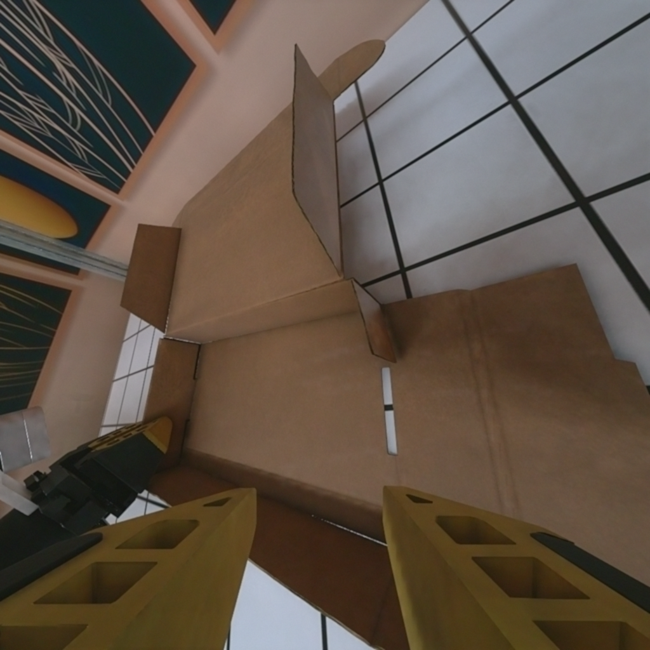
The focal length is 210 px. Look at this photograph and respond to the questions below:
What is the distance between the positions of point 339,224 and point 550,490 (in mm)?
178

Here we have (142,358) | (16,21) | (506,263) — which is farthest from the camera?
(142,358)

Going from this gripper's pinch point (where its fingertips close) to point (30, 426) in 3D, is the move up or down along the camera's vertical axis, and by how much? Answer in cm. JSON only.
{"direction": "down", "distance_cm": 2.3}

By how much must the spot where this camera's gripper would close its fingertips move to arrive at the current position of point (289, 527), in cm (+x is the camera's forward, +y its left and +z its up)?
(8.3, 2.4, -8.7)

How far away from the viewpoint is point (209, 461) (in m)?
0.240

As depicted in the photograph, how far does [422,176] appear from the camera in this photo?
180mm

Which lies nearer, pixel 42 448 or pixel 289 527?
pixel 289 527

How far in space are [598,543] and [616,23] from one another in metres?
0.285

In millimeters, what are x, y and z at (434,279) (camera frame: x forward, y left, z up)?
(154, -79, 33)

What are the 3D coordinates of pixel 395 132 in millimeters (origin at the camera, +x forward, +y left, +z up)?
(208, -69, 188)

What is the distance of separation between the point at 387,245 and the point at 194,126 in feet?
1.313

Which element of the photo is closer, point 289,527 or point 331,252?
point 331,252

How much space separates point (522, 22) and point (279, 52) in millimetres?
272

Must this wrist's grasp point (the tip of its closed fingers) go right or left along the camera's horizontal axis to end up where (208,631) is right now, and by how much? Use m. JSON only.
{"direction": "left", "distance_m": 0.021}

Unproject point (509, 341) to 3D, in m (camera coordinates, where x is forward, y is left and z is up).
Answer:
(0.119, -0.103, -0.009)

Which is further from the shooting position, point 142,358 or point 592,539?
point 142,358

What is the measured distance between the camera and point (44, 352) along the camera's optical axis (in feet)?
1.616

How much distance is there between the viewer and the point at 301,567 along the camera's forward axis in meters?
0.121

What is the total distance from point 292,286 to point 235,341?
151 mm

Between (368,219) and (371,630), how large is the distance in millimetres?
256

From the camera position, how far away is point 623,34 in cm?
12.7

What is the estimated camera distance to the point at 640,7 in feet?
0.412

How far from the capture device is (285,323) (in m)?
0.217

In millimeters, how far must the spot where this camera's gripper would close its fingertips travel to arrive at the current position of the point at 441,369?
106

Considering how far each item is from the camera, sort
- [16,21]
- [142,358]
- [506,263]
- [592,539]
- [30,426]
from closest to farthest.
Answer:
1. [592,539]
2. [506,263]
3. [30,426]
4. [16,21]
5. [142,358]

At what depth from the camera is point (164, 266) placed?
282mm

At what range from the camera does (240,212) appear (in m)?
0.224
